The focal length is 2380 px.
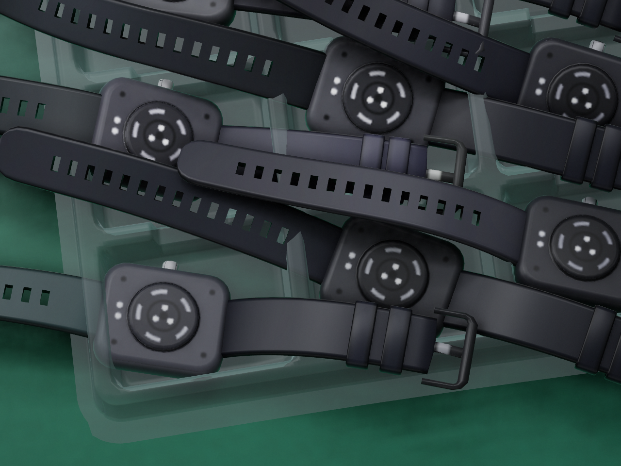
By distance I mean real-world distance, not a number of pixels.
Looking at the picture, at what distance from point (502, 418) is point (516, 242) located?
2.43 inches

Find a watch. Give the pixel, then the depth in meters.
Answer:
(150, 328), 0.818 meters

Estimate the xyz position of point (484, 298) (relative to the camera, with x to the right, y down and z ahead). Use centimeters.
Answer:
(6.0, 2.3, 81.6)

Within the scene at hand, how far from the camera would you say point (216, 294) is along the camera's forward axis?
0.827 metres

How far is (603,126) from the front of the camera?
2.717ft

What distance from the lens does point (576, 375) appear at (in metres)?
0.833

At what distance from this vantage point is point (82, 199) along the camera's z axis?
32.40 inches

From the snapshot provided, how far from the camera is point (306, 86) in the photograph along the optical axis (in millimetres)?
835

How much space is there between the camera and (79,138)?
82.6 cm

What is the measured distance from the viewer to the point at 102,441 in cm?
82.7

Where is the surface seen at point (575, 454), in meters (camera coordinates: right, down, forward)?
(0.092, 0.077, 0.826)

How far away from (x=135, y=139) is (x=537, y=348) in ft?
0.513

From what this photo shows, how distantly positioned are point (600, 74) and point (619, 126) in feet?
0.072

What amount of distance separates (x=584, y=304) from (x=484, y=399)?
5.1 cm

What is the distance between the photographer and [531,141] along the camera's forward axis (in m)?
0.827
